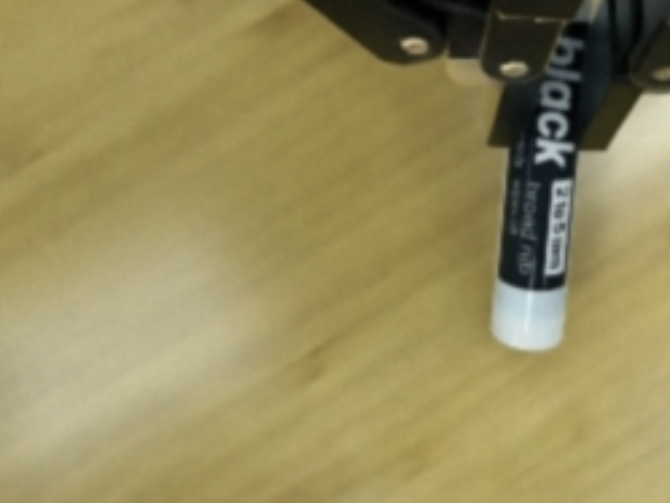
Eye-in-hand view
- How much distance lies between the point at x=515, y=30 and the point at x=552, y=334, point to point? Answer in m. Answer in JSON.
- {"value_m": 0.092}
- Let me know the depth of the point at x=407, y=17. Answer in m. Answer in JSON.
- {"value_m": 0.108}
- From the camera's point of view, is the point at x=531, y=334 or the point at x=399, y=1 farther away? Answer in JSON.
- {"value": "point at x=531, y=334"}
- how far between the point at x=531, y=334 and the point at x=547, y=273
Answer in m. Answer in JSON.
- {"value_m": 0.017}
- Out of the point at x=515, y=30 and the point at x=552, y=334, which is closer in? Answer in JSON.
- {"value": "point at x=515, y=30"}
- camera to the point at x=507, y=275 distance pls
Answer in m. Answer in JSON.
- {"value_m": 0.174}
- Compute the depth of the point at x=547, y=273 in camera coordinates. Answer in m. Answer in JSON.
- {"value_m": 0.170}
